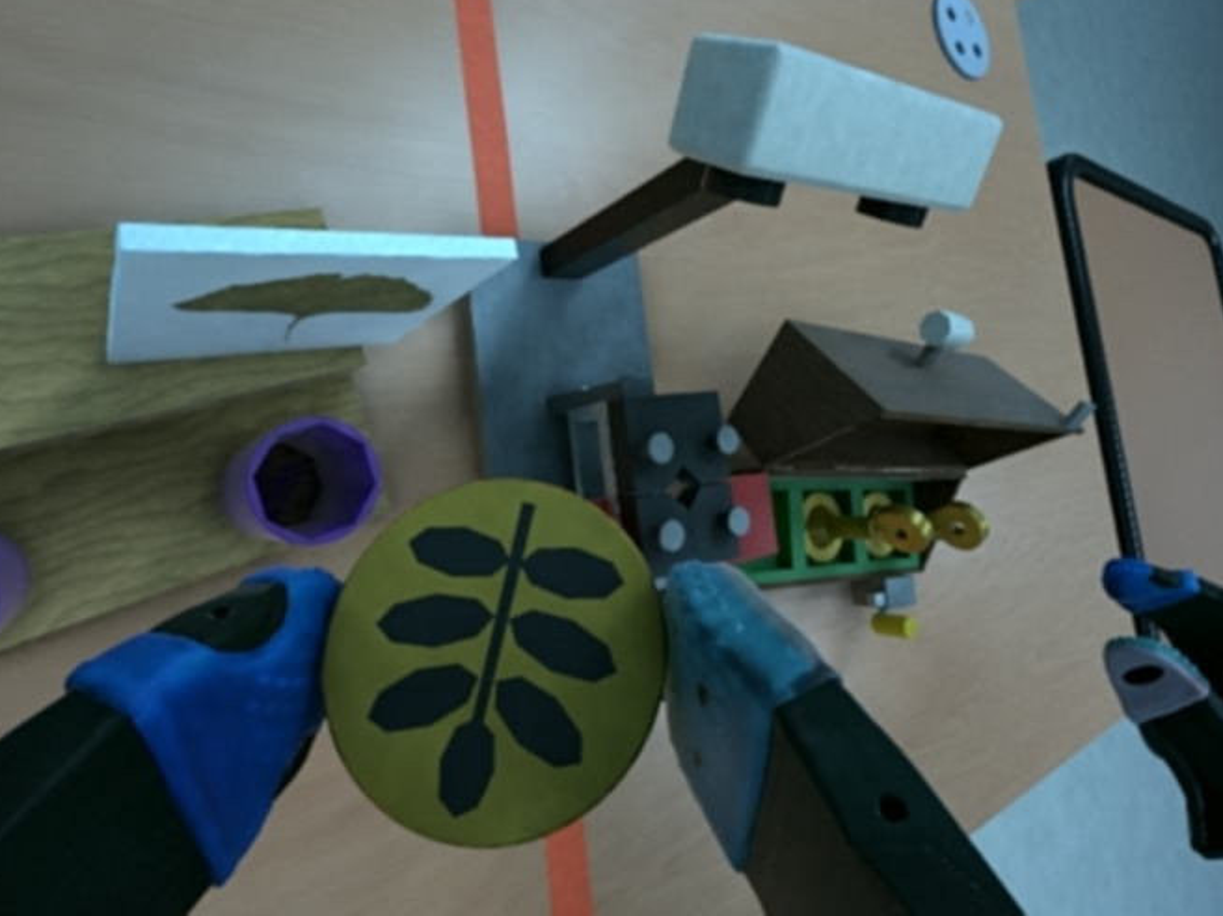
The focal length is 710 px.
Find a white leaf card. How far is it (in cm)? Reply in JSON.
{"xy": [352, 302], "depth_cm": 20.2}
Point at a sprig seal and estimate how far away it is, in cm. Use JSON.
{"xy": [496, 626], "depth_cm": 8.3}
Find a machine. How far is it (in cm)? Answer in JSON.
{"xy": [752, 138], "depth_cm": 16.8}
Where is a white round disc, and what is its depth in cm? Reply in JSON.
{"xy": [948, 8], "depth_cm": 62.6}
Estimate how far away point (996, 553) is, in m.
0.540
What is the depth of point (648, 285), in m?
0.386
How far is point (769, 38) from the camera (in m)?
0.480
